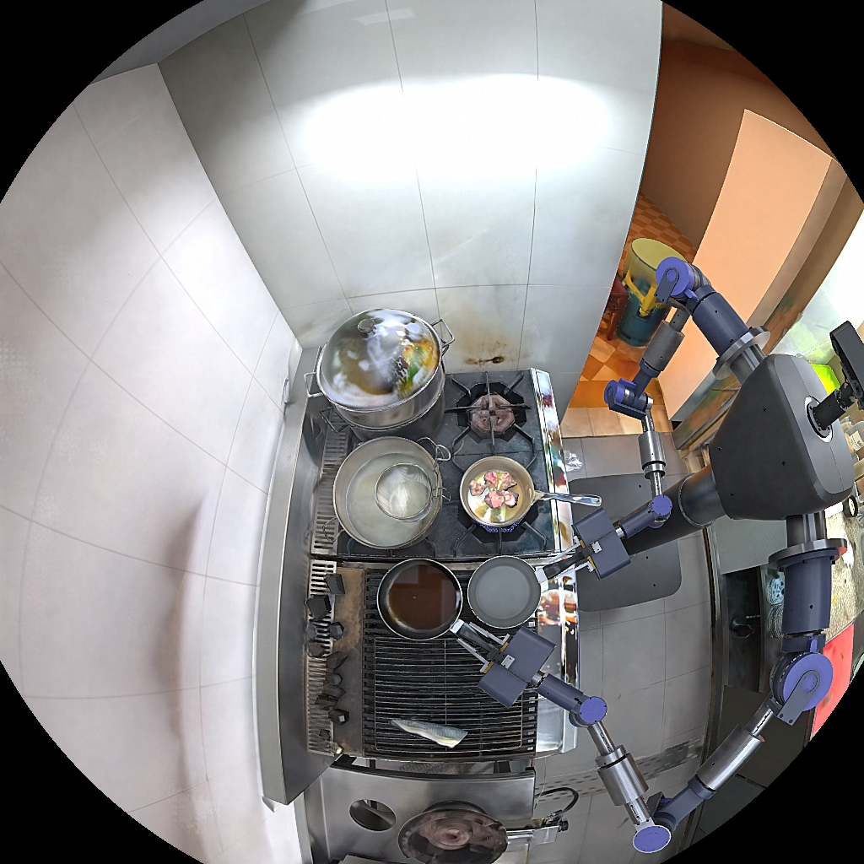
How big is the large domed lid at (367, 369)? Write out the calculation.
Actual span ≈ 29.1 cm
Edges: (335, 402), (419, 319)
Apparent span = √((419 - 335)² + (402 - 319)²) = 118 px
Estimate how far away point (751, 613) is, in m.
1.047
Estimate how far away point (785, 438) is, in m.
0.332
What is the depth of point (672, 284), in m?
0.571
